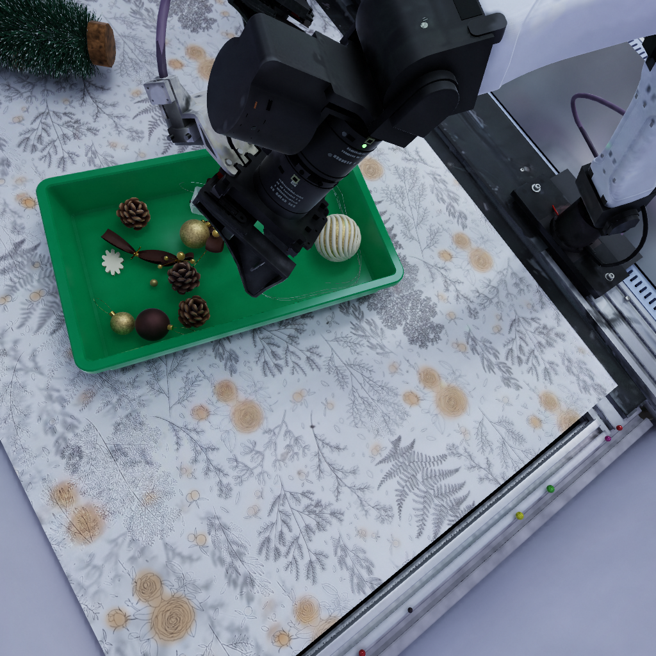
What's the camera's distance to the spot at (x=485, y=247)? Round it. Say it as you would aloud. sixty-eight centimetres
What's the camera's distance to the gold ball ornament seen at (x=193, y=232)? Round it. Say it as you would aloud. fifty-seven centimetres
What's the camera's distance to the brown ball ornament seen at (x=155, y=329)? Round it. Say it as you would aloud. fifty-three centimetres
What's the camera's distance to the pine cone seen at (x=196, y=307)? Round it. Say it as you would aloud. fifty-four centimetres
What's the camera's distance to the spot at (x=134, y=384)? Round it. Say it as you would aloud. fifty-four centimetres
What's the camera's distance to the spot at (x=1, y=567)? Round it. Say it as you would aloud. thirty-nine centimetres
